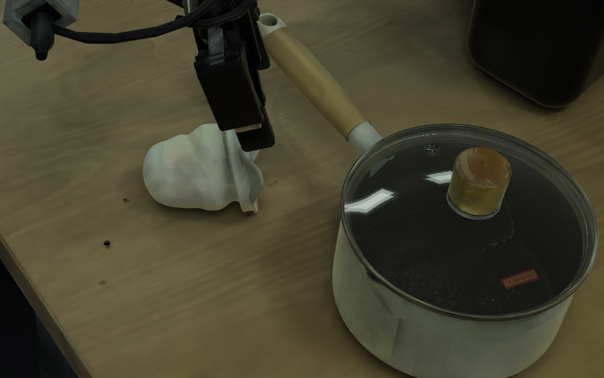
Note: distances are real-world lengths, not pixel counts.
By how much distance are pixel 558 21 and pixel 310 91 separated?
0.655 feet

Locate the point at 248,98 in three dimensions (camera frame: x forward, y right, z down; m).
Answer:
(0.783, -0.031, -0.053)

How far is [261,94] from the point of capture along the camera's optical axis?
0.816 m

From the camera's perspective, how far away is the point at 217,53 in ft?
2.518

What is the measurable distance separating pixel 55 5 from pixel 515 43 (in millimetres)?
446

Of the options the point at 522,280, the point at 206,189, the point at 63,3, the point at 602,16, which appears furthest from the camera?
the point at 602,16

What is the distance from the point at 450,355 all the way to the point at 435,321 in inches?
1.34

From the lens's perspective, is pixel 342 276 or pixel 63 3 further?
pixel 342 276

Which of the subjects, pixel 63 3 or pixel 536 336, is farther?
pixel 536 336

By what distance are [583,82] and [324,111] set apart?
23.0 cm

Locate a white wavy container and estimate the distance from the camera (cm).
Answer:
[196, 164], 93.3 cm

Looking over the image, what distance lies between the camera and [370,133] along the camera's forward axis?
93.6 centimetres

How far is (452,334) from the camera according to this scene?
0.842 m

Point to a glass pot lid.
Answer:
(470, 210)

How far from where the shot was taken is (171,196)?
0.945 metres

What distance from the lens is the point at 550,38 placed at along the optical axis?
101.9 centimetres

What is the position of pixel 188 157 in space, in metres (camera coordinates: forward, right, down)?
(0.935, -0.079, -0.022)

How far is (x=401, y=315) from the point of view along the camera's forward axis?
2.778 ft

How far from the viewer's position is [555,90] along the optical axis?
1.051 meters
